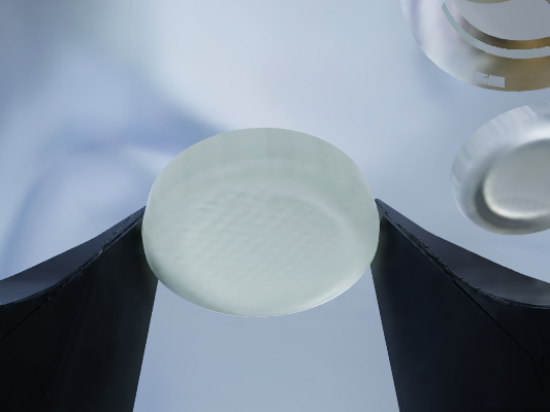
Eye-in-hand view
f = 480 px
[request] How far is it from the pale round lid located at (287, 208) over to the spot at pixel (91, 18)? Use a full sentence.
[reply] Measured in 3D, the distance from the pale round lid located at (287, 208) to the spot at pixel (91, 18) is 11.3 cm.
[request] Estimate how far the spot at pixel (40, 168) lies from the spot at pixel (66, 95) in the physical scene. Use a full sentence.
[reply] The estimated distance from the spot at pixel (40, 168) to the spot at pixel (66, 95) is 3.2 cm.
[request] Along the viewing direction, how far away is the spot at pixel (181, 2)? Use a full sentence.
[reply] The spot at pixel (181, 2) is at a depth of 17.6 cm.
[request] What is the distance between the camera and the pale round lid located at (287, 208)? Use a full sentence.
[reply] The estimated depth of the pale round lid located at (287, 208) from the camera is 11.9 cm.
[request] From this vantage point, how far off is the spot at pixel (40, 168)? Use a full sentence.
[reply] The spot at pixel (40, 168) lies at roughly 19.2 cm from the camera.
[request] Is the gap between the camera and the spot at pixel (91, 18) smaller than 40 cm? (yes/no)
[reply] yes
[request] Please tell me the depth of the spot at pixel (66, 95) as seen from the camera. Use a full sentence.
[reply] The scene depth at the spot at pixel (66, 95) is 18.8 cm.
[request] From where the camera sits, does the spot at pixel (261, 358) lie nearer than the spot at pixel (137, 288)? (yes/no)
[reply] no
